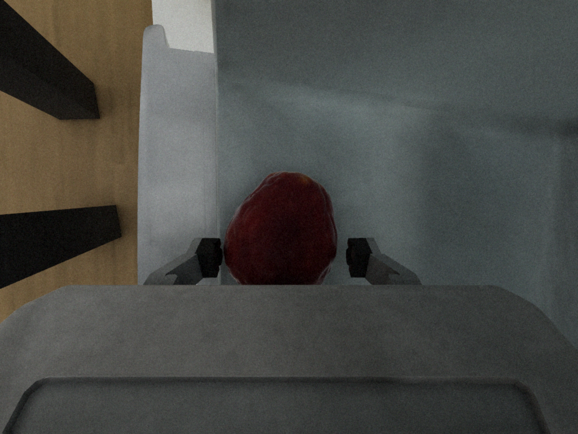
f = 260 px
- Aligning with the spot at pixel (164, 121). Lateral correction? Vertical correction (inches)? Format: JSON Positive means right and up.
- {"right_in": -4.1, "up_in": 2.1}
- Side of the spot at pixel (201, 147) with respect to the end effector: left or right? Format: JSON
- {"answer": "left"}
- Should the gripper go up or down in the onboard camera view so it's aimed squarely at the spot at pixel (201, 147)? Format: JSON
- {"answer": "up"}
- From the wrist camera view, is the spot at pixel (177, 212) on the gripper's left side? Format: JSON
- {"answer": true}
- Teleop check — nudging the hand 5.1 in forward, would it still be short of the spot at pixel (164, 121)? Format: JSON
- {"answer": false}
